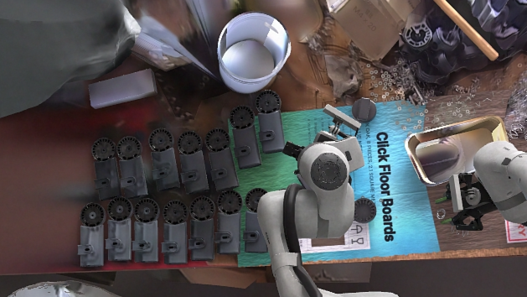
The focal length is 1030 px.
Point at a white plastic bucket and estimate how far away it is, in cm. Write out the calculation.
Position in the image: (250, 63)
Opposite edges: (224, 27), (276, 73)
Span in the image = √((276 - 224)² + (73 - 27)²) = 69 px
Real span ≈ 17.4 cm
Distance = focal length · real span / span in the image = 1030 · 17.4 / 69 = 259.7 cm
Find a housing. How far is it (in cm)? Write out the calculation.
Position in the image: (226, 173)
Opposite edges: (215, 127), (227, 189)
Span in the image = √((227 - 215)² + (189 - 127)²) = 63 px
Real span ≈ 16.9 cm
Distance = focal length · real span / span in the image = 1030 · 16.9 / 63 = 276.3 cm
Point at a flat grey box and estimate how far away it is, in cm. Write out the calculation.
Position in the image: (146, 82)
Opposite edges: (89, 96), (154, 81)
Span in the image = √((154 - 89)² + (96 - 81)²) = 67 px
Real span ≈ 17.8 cm
Distance = focal length · real span / span in the image = 1030 · 17.8 / 67 = 273.6 cm
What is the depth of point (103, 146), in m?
2.671
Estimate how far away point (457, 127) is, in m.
2.478
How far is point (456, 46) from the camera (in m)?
2.504
